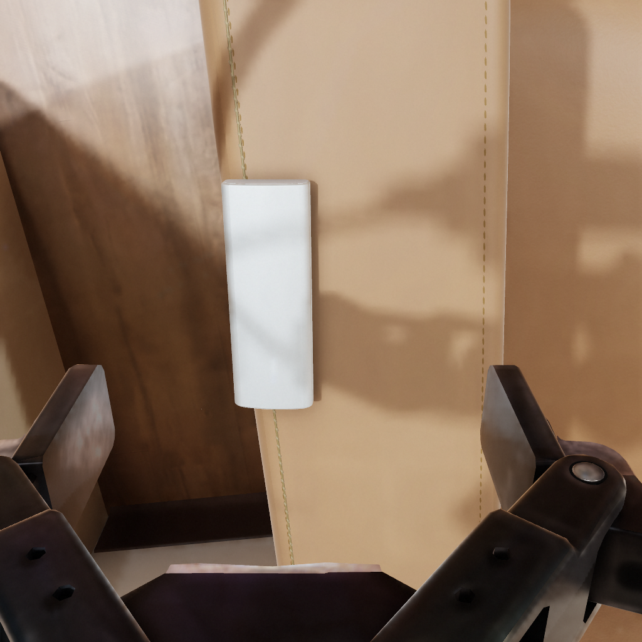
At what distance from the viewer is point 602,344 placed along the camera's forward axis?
0.522 m

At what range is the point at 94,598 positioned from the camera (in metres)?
0.079

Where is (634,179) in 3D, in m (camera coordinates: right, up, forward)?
(0.216, 0.097, 0.465)

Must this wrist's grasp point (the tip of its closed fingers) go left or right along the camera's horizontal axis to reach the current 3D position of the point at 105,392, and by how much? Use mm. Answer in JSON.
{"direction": "left", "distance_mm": 42}

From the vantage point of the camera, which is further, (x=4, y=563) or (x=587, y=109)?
(x=587, y=109)

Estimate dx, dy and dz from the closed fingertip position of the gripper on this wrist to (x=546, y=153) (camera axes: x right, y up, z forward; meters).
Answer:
(0.162, 0.129, 0.298)

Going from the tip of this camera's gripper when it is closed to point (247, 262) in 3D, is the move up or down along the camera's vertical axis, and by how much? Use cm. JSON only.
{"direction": "up", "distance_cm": 3.5}

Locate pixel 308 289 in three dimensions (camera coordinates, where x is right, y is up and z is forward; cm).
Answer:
(-0.5, 1.2, 25.4)

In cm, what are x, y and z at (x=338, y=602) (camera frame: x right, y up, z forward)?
(0.2, -3.7, 8.9)

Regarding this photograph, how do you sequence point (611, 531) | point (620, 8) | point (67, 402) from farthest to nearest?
1. point (620, 8)
2. point (67, 402)
3. point (611, 531)

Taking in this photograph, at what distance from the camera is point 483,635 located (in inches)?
2.97

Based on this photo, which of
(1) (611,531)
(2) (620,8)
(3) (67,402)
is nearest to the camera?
(1) (611,531)

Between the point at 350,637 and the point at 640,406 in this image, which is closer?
the point at 350,637

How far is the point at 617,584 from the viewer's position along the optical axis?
0.109m

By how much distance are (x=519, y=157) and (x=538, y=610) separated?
428mm

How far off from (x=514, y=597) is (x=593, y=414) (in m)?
0.516

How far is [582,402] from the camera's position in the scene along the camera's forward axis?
0.550 metres

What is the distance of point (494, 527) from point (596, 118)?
1.405 feet

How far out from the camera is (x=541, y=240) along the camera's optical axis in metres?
0.491

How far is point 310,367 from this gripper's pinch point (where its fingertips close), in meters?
0.099

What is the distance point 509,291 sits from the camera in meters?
0.515

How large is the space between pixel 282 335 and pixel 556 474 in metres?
0.160

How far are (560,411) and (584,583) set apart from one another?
485 mm

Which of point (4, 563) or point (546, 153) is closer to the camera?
point (4, 563)

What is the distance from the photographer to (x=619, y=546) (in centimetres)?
10.7

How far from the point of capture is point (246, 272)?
250 mm

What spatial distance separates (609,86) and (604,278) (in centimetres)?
13.5
